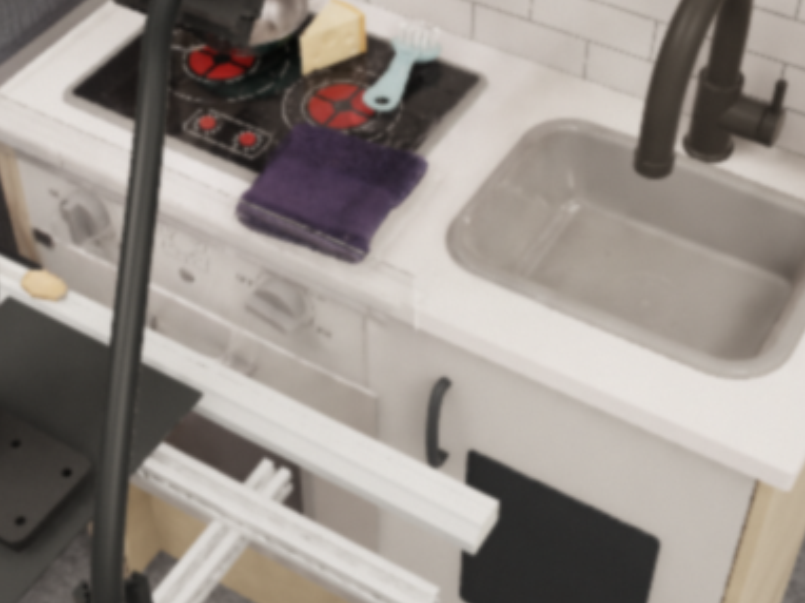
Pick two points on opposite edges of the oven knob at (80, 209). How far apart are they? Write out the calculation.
True size: about 4.0 cm
Edges: (71, 191), (95, 237)
Size in the image = sqrt((95 - 71)^2 + (237 - 191)^2) = 52 px
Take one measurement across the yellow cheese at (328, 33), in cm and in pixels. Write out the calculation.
True size: about 4.2 cm
Edges: (320, 10), (339, 60)
Size in the image = sqrt((339 - 320)^2 + (60 - 10)^2) = 53 px
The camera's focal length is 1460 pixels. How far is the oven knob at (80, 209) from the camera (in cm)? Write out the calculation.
Depth = focal length * true size / size in the image = 1460 * 4.0 / 52 = 112.3 cm
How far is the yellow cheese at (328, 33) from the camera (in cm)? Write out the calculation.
Depth = focal length * true size / size in the image = 1460 * 4.2 / 53 = 115.7 cm
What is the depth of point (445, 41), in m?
1.173
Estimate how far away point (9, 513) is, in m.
0.837
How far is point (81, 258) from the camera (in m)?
1.179
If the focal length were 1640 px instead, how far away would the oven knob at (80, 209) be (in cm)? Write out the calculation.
Depth = focal length * true size / size in the image = 1640 * 4.0 / 52 = 126.2 cm
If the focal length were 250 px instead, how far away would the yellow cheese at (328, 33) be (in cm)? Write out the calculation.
Depth = focal length * true size / size in the image = 250 * 4.2 / 53 = 19.8 cm
